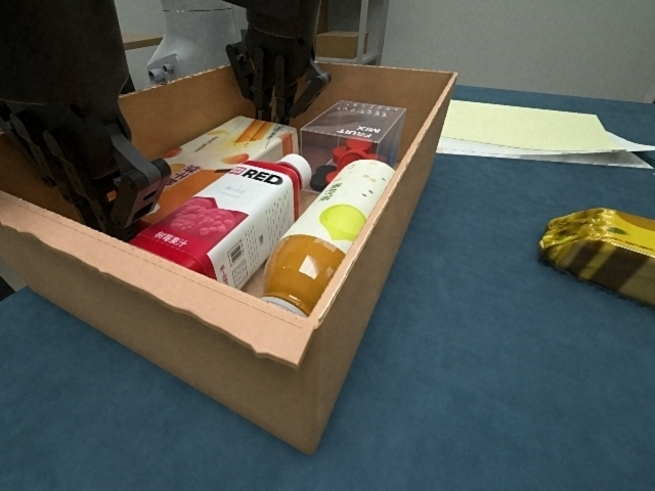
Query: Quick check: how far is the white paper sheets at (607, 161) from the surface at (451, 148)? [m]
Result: 0.196
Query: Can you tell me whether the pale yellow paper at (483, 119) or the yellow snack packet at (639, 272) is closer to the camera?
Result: yellow snack packet
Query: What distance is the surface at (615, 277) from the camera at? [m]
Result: 0.245
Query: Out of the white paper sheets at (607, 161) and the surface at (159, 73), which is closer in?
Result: white paper sheets at (607, 161)
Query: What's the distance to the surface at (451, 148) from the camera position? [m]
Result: 0.454
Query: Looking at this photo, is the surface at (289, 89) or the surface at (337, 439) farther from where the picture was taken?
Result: surface at (289, 89)
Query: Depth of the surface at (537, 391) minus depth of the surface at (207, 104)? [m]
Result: -0.152
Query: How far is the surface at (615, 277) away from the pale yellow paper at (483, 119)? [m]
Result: 0.394
